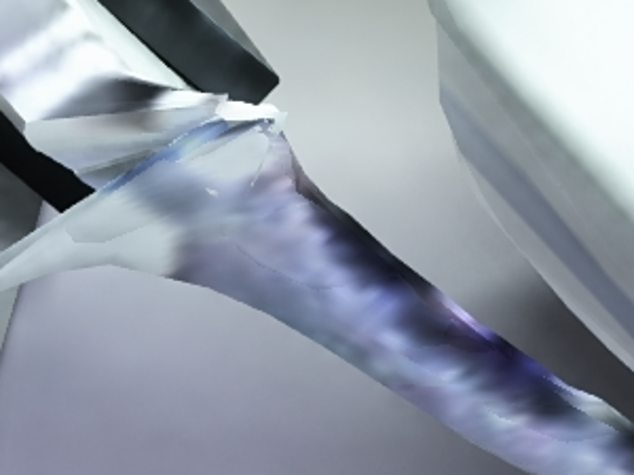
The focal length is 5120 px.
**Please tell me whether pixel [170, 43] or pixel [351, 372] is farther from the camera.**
pixel [351, 372]

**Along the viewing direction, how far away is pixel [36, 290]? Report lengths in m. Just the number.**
0.673

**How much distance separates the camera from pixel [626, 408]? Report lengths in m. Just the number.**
0.658

